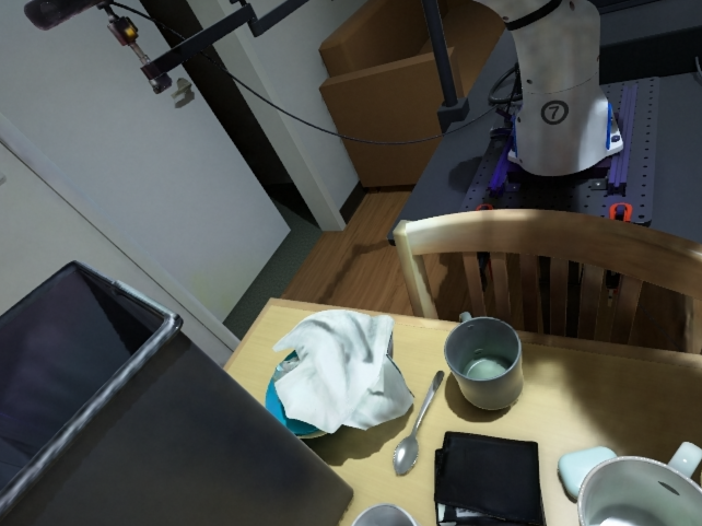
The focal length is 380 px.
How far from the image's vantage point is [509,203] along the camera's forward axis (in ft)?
2.295

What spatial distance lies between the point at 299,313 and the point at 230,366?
0.159 m

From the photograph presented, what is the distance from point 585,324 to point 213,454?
55.2cm

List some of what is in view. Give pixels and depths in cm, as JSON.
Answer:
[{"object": "chair", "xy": [489, 229], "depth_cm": 57.6}, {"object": "grey trash bin", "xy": [80, 366], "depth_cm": 39.6}, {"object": "white cloth", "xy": [354, 370], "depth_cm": 48.2}, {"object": "black wallet", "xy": [487, 471], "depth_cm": 40.8}, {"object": "grey mug", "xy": [482, 352], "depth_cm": 51.3}]

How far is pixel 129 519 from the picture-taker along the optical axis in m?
0.246

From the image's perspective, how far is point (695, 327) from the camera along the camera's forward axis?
3.747 ft

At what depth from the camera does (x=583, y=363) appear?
46.5 cm

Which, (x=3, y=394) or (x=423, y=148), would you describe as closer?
(x=3, y=394)

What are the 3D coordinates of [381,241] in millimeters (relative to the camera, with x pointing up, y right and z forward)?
(113, 168, 2069)

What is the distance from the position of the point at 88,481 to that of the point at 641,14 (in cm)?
121.5

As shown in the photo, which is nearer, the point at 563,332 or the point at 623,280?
the point at 623,280

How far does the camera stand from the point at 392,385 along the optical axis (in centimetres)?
47.0

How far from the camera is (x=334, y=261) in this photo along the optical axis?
2.104 m

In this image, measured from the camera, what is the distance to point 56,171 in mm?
1137

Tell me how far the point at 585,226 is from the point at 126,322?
1.841 feet

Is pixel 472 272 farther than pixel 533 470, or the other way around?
pixel 472 272

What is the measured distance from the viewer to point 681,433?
37.6 cm

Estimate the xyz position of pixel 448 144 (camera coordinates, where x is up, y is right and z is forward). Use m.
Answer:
(0.291, 0.246, 0.954)
